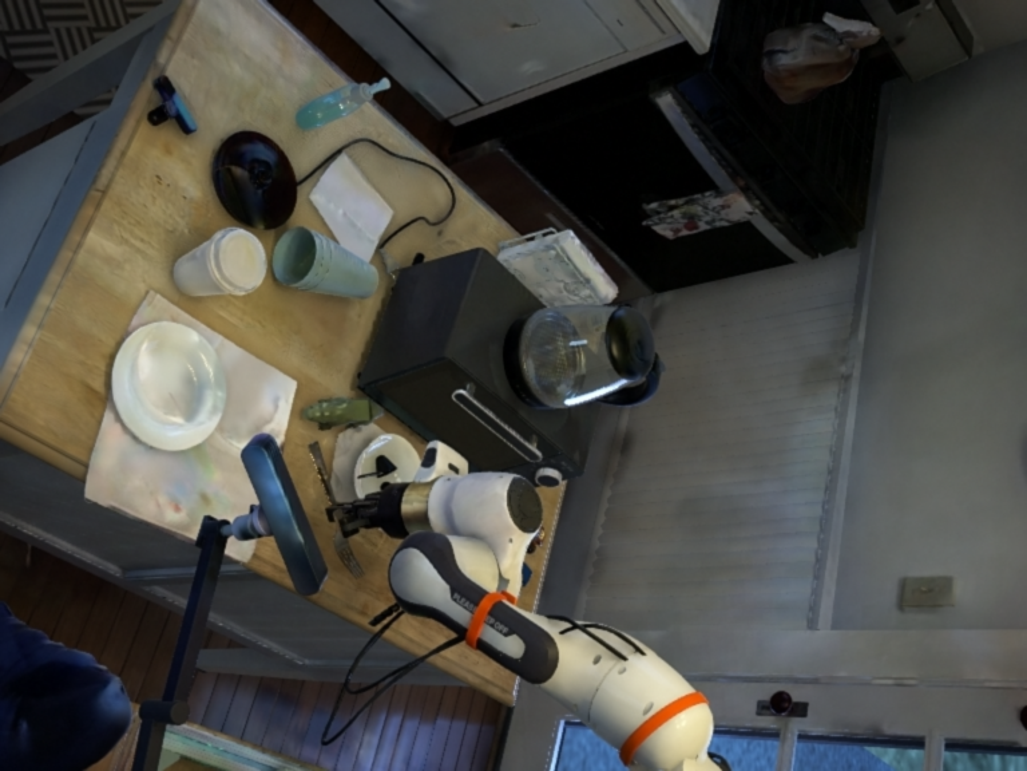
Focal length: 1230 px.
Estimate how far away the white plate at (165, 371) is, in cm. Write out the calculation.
True size ≈ 17.1 cm
Edge pixels: (124, 342), (213, 430)
Size in pixels = √((213 − 124)² + (430 − 342)²) = 125 px
Depth = focal length × true size / size in pixels = 1230 × 17.1 / 125 = 168.3 cm
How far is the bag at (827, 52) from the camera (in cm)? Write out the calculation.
True size ≈ 29.1 cm
Edge pixels: (764, 75), (885, 32)
Size in pixels = √((885 − 764)² + (75 − 32)²) = 128 px
Depth = focal length × true size / size in pixels = 1230 × 29.1 / 128 = 279.6 cm
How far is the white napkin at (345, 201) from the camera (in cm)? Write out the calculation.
True size ≈ 14.2 cm
Edge pixels: (323, 174), (378, 242)
Size in pixels = √((378 − 323)² + (242 − 174)²) = 87 px
Depth = focal length × true size / size in pixels = 1230 × 14.2 / 87 = 200.8 cm
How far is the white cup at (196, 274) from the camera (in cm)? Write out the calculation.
True size ≈ 6.1 cm
Edge pixels: (189, 253), (203, 295)
Size in pixels = √((203 − 189)² + (295 − 253)²) = 44 px
Depth = focal length × true size / size in pixels = 1230 × 6.1 / 44 = 170.5 cm
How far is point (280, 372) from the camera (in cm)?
180.9
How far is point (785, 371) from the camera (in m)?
3.404
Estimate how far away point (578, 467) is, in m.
1.986
